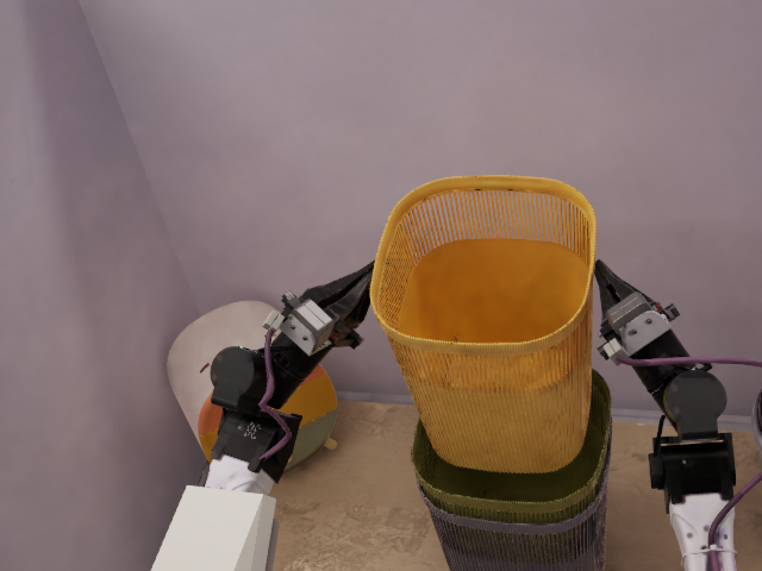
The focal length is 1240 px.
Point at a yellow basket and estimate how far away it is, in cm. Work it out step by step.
Pixel: (517, 406)
Edges: (476, 469), (486, 174)
Size in pixels = √((486 − 476)² + (469 − 174)²) = 295 px
Real size ≈ 36.5 cm
Depth = focal length × real size ÷ size in pixels = 1240 × 36.5 ÷ 295 = 153.4 cm
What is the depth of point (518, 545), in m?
1.589
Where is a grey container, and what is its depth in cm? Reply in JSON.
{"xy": [593, 514], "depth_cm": 157.9}
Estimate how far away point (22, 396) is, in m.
1.626
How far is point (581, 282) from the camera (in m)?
1.528
